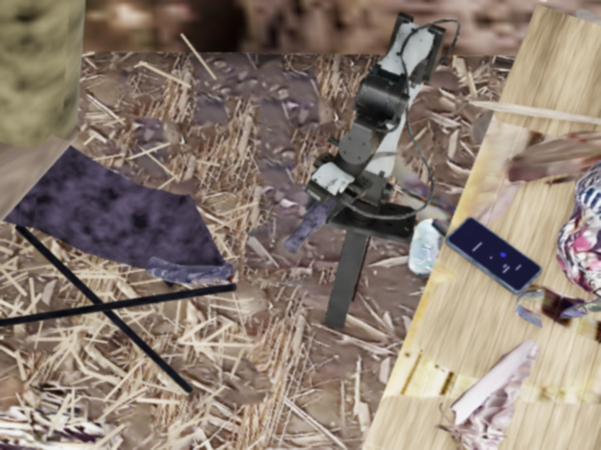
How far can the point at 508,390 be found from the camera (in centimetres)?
283.8

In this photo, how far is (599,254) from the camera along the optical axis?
9.817ft

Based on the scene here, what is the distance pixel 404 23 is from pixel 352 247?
532mm

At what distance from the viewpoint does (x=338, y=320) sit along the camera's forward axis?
3.635 m

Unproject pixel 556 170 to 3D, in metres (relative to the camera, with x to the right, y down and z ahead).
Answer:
(0.472, -0.101, 3.187)

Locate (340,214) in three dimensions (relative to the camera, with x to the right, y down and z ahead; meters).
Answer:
(0.078, -0.021, 3.361)

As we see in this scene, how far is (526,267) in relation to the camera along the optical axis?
304.1cm

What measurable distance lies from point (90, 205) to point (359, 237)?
53.0 centimetres

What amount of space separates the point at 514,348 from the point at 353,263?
640 millimetres

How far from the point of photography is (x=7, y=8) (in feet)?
8.105

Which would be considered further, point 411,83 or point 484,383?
point 411,83

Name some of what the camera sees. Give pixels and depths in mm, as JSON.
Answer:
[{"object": "long wooden stick", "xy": [535, 112], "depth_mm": 3278}, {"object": "smartphone", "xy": [515, 277], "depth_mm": 3023}, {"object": "dark twisted strip", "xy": [528, 315], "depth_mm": 2959}, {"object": "flat brown slab", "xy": [538, 157], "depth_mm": 3209}, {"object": "folding stool", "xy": [131, 214], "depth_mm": 3328}]

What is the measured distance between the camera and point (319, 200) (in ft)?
9.656

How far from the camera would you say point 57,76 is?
8.590ft

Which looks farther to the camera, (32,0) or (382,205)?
(382,205)

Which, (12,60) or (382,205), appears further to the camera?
(382,205)

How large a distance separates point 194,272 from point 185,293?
0.077 m

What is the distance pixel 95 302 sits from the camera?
3.348m
